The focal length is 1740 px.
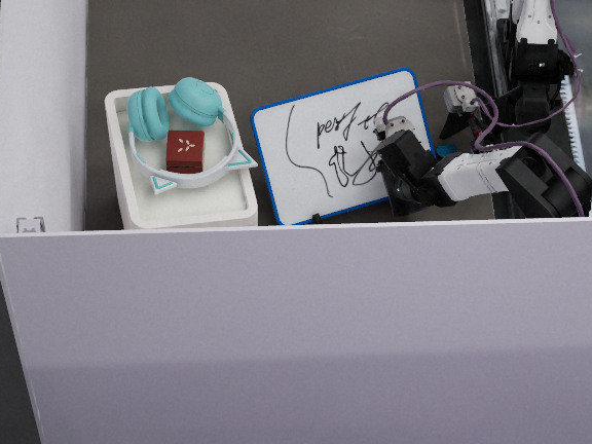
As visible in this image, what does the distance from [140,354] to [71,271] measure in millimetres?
201

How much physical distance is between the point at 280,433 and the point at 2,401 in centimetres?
148.0

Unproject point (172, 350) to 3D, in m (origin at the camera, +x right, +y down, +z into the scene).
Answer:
(-0.149, 0.155, 2.095)

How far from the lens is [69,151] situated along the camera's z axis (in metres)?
2.800

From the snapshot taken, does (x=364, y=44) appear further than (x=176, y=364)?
Yes

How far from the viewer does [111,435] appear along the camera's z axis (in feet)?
7.460

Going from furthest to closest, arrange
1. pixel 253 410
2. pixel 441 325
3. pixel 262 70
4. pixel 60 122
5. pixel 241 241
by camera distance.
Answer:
pixel 262 70 → pixel 60 122 → pixel 253 410 → pixel 441 325 → pixel 241 241

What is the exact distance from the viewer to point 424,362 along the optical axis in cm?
214.4

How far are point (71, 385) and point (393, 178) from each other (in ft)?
2.905

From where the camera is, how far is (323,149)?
2948mm

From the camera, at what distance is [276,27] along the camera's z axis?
322.3 centimetres

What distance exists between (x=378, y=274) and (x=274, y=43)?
1298 mm

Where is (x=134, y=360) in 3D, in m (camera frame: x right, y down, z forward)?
(-0.196, 0.167, 2.110)

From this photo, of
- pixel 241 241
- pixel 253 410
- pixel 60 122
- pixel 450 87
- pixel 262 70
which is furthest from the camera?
pixel 262 70

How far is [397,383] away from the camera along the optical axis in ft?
7.179

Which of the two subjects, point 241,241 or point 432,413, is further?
point 432,413

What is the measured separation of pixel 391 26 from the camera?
3.226 m

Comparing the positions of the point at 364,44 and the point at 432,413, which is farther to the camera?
the point at 364,44

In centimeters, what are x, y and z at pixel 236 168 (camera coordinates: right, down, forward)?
(-9.2, -8.4, 270.9)

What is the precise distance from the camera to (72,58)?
2924 millimetres

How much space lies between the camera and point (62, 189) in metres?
2.655

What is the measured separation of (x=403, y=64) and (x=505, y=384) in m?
1.094

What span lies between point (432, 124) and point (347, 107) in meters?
0.214
